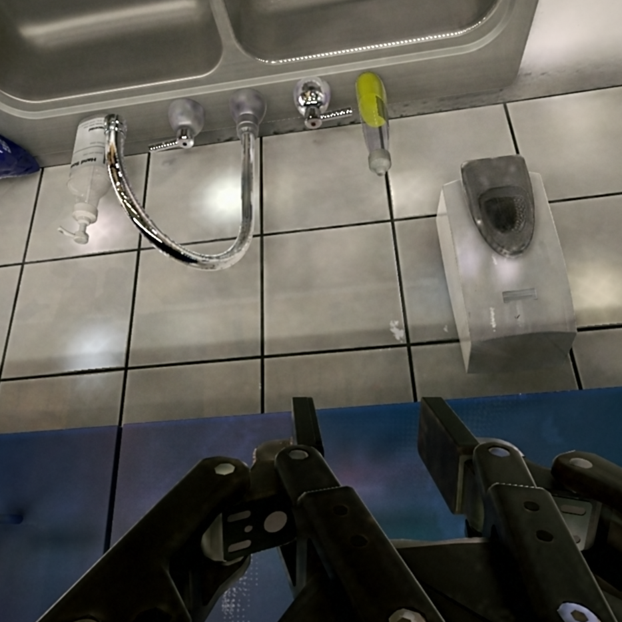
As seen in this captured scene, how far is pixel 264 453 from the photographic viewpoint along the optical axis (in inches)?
5.30

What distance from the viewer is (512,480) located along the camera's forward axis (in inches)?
4.48

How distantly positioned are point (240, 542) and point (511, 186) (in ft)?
2.01

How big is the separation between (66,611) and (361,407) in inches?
8.26

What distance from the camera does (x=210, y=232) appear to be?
0.79 m

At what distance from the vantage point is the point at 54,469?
0.28 metres

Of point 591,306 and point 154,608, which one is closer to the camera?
point 154,608

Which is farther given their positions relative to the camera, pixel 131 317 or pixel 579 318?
pixel 131 317

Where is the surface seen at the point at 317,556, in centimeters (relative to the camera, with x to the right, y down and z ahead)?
(0.1, 5.0, 9.9)

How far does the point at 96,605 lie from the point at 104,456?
22.7 cm

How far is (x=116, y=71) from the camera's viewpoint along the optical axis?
30.59 inches

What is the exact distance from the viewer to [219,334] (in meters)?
0.72

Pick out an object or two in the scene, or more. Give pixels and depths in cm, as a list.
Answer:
- dish soap bottle (375, 137): 70.8 cm
- pump bottle (90, 174): 74.3 cm
- faucet handle (313, 116): 74.1 cm
- dispenser (505, 184): 62.6 cm
- faucet spout (170, 248): 56.2 cm

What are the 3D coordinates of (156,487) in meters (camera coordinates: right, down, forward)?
(-0.086, 0.098, 0.272)

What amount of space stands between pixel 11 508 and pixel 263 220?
0.58 metres

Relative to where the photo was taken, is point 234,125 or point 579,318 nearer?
point 579,318

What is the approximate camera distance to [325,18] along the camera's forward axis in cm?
74.7

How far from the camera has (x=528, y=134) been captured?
784 millimetres
